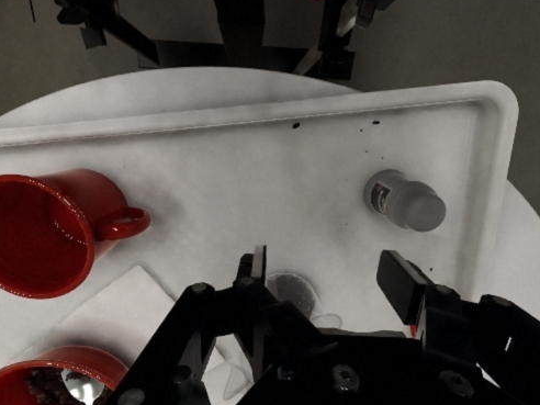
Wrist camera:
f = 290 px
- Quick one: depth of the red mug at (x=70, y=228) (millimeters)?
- 272 mm.
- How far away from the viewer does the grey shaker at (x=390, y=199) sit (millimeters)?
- 229 mm.
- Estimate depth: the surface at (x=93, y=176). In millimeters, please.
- 244 mm.
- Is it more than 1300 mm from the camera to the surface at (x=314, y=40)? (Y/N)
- N.
